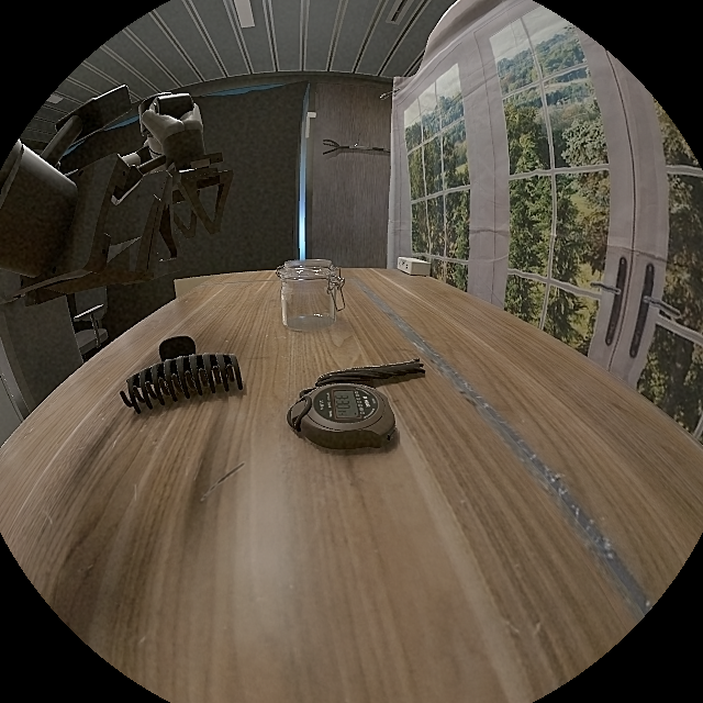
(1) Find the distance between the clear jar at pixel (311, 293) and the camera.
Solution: Approximately 33.8 centimeters
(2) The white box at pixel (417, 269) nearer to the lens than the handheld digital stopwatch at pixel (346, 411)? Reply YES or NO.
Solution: NO
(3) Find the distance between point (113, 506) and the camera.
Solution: Approximately 9.9 centimeters
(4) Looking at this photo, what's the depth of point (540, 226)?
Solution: Approximately 37.3 centimeters
